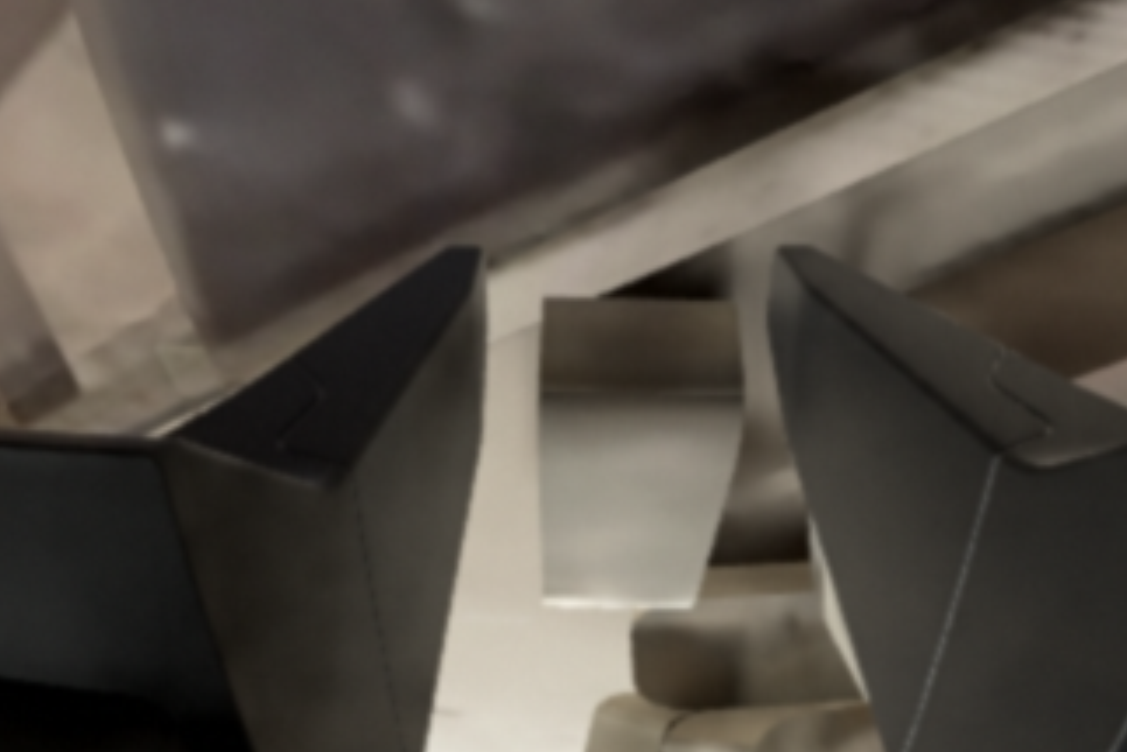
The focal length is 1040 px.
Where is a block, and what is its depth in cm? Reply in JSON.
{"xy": [652, 487], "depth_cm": 12.3}
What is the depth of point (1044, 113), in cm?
10.7
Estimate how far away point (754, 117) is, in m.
0.126
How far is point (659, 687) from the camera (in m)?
0.165
